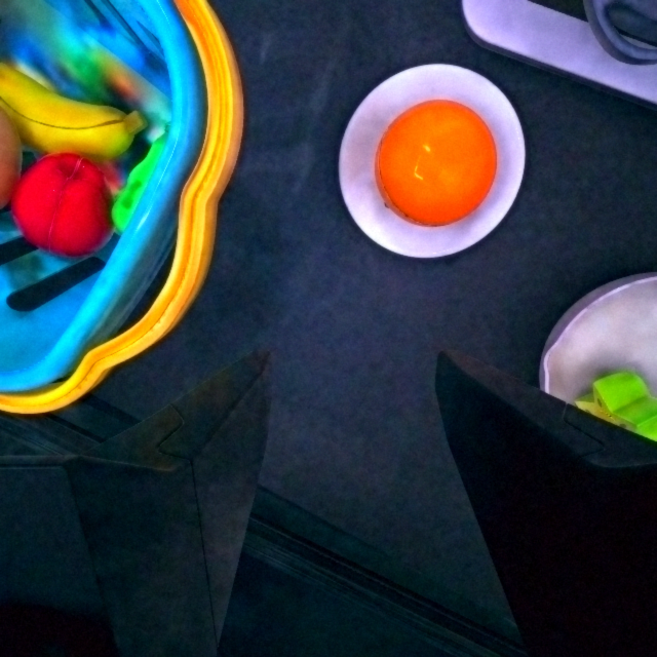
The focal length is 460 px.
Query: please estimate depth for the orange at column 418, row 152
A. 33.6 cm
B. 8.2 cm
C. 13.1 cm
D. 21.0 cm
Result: D
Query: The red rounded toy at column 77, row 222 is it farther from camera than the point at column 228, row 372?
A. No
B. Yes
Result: B
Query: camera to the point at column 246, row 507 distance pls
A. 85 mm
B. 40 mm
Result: A
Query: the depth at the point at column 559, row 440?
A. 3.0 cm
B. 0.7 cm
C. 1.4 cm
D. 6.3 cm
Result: D
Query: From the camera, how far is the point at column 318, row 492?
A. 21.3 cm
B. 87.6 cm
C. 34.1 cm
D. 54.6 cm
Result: C
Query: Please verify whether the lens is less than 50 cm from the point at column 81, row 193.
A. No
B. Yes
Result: B
